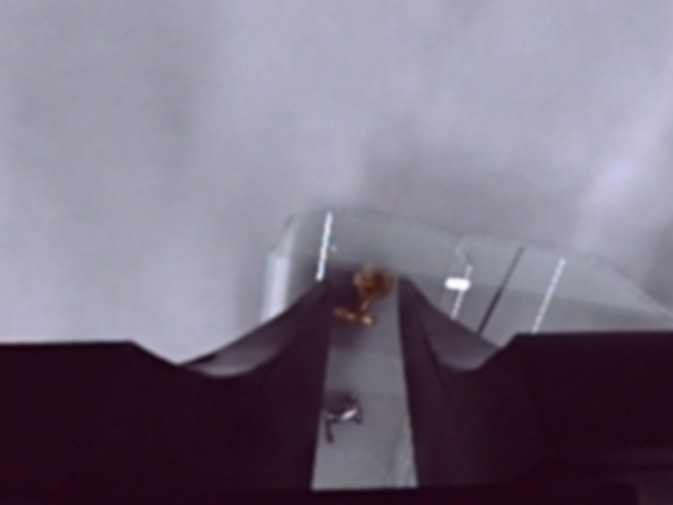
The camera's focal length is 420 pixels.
I want to know the distance between the gripper fingertips and pixel (442, 90).
=> 67 mm, roughly.
gripper has to go right for pixel (25, 205)? (yes/no)
=> No.
the depth at pixel (25, 205)?
=> I'd estimate 145 mm.
